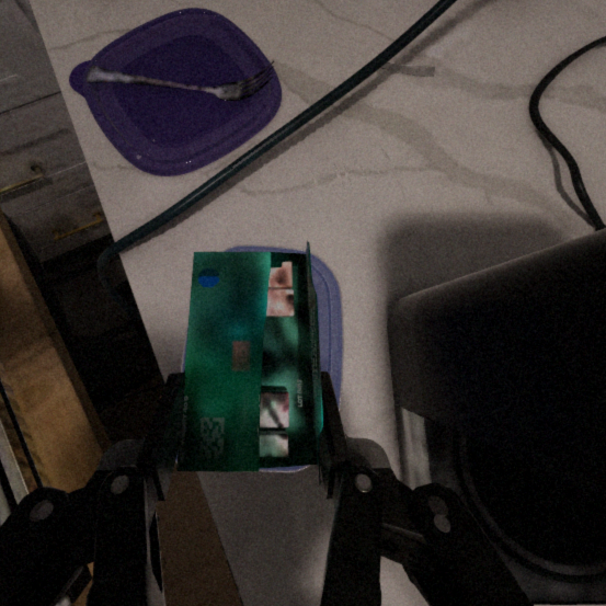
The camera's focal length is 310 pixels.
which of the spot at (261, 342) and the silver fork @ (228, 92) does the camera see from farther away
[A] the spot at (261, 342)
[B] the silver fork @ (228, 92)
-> [B] the silver fork @ (228, 92)
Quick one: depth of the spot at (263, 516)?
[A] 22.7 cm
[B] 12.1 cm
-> [A] 22.7 cm
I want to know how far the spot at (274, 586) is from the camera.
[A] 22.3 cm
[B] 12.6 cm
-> [A] 22.3 cm
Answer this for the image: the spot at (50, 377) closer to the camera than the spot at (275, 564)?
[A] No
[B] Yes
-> [A] No
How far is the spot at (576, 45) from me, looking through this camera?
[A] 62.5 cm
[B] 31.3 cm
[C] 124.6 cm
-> [B] 31.3 cm
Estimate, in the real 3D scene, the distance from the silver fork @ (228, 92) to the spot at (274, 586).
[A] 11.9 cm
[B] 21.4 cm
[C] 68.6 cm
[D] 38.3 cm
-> [D] 38.3 cm
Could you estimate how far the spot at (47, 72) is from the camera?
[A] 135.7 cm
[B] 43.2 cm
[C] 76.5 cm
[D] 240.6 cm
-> [B] 43.2 cm
